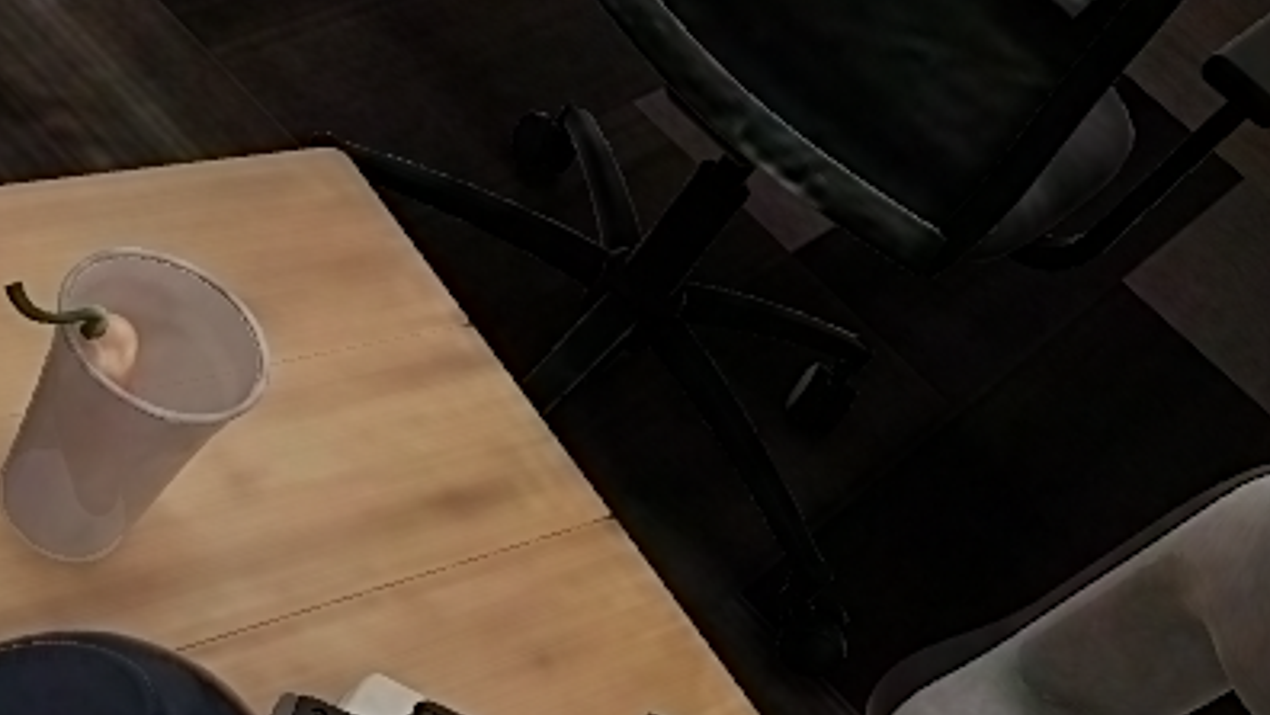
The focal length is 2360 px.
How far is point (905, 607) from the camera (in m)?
2.258
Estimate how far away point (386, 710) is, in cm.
111.8
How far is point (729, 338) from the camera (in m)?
2.445
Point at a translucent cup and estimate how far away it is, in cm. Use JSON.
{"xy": [84, 437], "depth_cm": 106.5}
